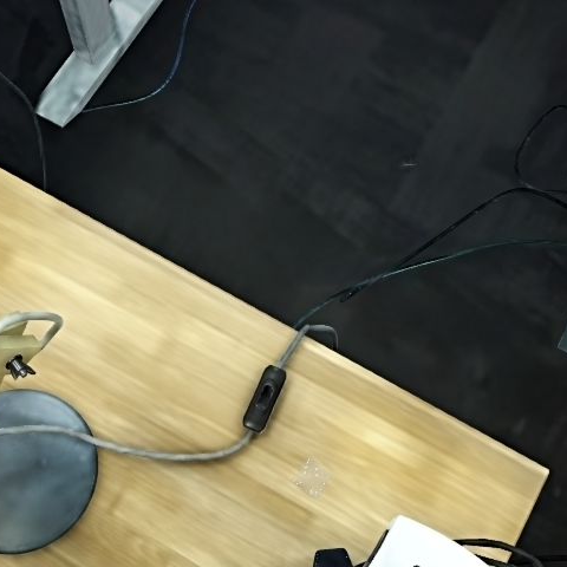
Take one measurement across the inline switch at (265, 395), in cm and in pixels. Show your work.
Actual span ≈ 6.4 cm
Edges: (251, 429), (278, 367)
Span in the image = √((278 − 251)² + (429 − 367)²) = 68 px
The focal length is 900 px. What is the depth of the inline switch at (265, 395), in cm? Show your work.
Distance = focal length × actual span / span in the image = 900 × 6.4 / 68 = 84.7 cm
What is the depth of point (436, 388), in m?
1.609
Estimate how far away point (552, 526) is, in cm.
152.3
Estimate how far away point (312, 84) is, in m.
1.828
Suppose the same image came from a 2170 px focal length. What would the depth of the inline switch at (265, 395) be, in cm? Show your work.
Distance = focal length × actual span / span in the image = 2170 × 6.4 / 68 = 204.2 cm
